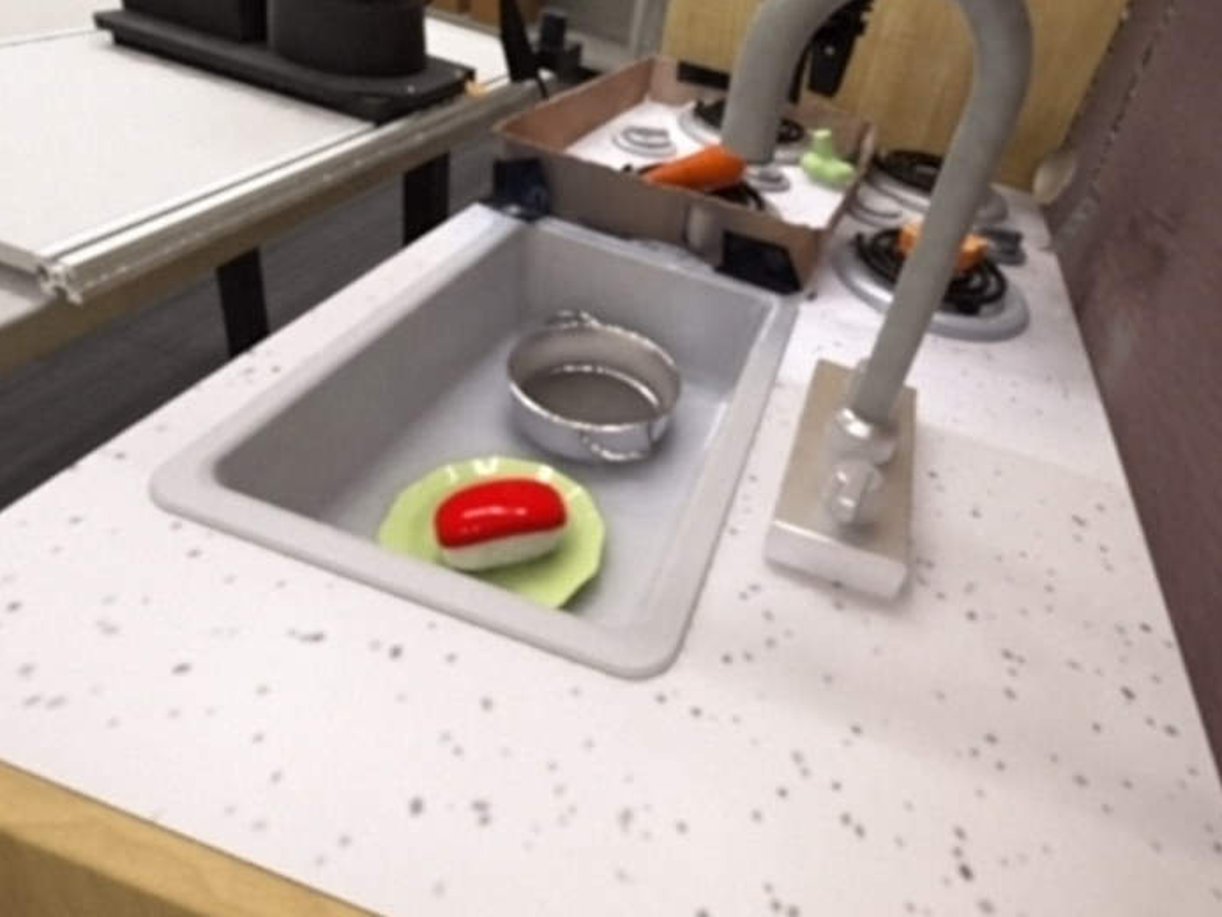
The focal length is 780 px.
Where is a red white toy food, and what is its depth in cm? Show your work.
Location: (523, 507)
Opposite edges: (434, 534), (566, 508)
Size in the image = √((566 − 434)² + (534 − 508)²) = 135 px
Physical size ≈ 5.4 cm
Distance from the camera = focal length × physical size / size in the image = 780 × 5.4 / 135 = 31.2 cm
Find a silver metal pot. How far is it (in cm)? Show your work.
Location: (587, 412)
Opposite edges: (508, 358), (665, 421)
Size in the image = √((665 − 508)² + (421 − 358)²) = 169 px
Physical size ≈ 9.0 cm
Distance from the camera = focal length × physical size / size in the image = 780 × 9.0 / 169 = 41.5 cm
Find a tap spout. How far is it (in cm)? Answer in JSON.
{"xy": [899, 336], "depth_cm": 29.6}
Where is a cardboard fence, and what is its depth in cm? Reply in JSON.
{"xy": [677, 216], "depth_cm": 46.7}
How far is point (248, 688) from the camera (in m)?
0.211
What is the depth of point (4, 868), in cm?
18.7
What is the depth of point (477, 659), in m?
0.232
